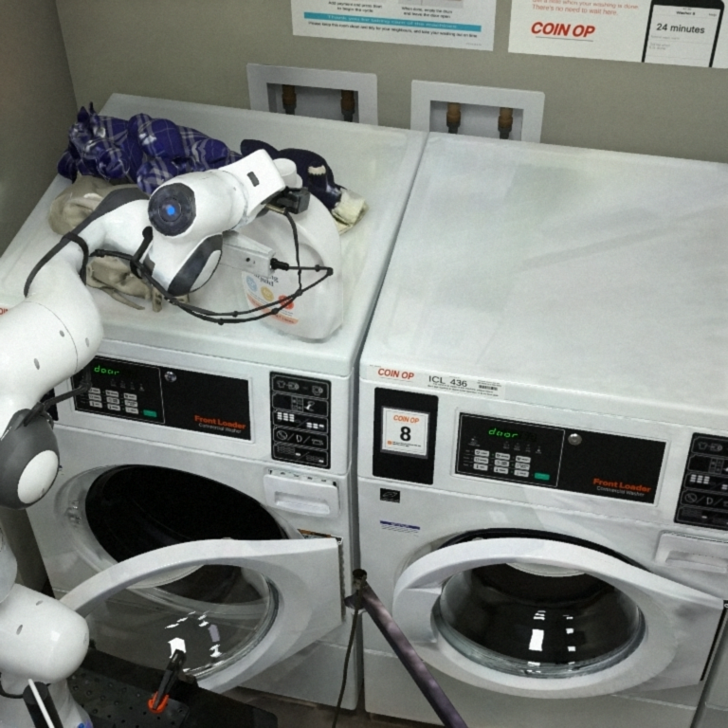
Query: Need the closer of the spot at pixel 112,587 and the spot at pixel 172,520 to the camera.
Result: the spot at pixel 112,587
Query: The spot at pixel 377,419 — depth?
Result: 6.9 ft
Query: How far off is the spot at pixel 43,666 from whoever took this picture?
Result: 5.4 ft
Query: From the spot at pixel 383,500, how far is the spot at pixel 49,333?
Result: 2.9 ft
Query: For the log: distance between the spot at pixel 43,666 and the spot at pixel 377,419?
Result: 2.4 ft
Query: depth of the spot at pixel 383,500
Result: 7.3 ft
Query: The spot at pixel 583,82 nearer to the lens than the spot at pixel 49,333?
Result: nope
